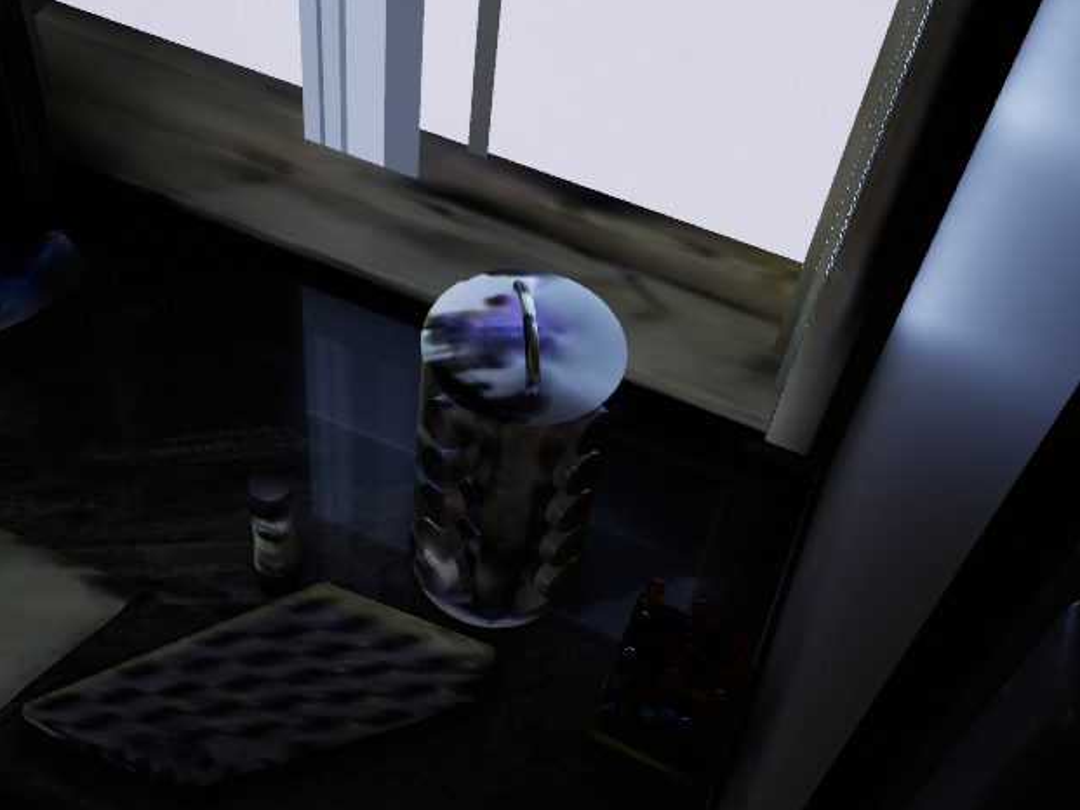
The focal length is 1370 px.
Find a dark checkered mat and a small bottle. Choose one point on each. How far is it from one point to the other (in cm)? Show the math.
Dark checkered mat: at (383, 687), depth ≈ 131.2 cm
Small bottle: at (279, 494), depth ≈ 129.8 cm
Difference in the image plane ≈ 21.0 cm
Depth difference = 131.2 - 129.8 = 1.4 cm
Total distance = √(difference in the image plane² + depth difference²) = √(21.0² + 1.4²) = 21.0 cm
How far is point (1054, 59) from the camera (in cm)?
81.5
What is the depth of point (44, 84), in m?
1.707
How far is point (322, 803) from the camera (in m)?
1.258
